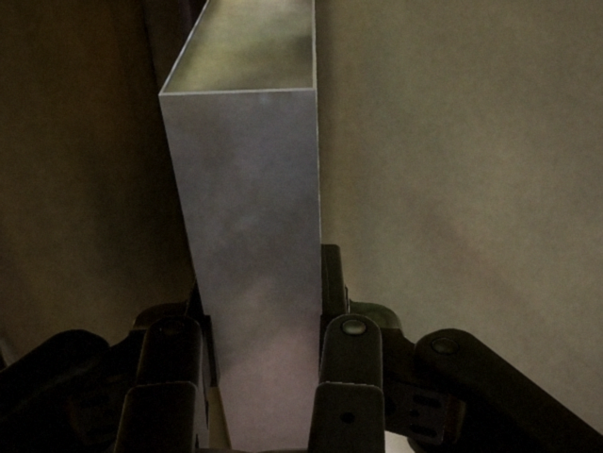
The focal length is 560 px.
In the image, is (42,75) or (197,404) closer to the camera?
(197,404)

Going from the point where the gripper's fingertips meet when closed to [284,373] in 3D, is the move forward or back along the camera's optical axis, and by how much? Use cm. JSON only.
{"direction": "back", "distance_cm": 2.5}

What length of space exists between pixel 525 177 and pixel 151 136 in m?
0.16

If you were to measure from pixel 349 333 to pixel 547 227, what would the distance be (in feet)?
0.27

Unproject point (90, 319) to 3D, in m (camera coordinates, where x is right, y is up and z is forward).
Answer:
(-0.101, -0.044, 0.268)

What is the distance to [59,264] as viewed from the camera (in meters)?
0.25

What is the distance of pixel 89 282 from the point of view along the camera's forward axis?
25.5 centimetres

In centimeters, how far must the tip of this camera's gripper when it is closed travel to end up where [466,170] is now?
7.6

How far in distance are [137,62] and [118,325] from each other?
4.92 inches

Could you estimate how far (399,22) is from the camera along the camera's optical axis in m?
0.20

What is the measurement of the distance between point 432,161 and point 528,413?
124 millimetres

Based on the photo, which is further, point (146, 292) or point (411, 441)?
point (146, 292)

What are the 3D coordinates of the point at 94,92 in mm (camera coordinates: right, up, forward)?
(-79, 52, 215)

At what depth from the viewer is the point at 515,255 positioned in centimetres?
18.0

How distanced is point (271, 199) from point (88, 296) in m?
0.18

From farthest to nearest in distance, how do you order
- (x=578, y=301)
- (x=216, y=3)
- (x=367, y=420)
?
(x=578, y=301), (x=216, y=3), (x=367, y=420)

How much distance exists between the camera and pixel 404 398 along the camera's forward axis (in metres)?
0.11

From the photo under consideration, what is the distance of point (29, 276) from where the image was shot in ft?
0.82

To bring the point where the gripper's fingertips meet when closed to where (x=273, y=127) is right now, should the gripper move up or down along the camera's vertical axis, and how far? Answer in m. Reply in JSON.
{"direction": "up", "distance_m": 0.031}

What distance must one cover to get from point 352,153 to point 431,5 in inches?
3.60

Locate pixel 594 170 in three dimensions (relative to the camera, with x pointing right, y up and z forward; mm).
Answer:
(75, 14, 143)

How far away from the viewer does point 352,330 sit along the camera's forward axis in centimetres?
11.7

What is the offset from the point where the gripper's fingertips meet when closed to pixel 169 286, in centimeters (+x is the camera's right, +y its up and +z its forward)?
(-6.2, -1.8, 13.1)

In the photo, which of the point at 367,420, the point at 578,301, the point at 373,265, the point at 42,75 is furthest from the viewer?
the point at 373,265

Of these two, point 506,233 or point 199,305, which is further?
point 506,233

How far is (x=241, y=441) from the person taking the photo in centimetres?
15.8

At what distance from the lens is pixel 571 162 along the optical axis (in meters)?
0.15
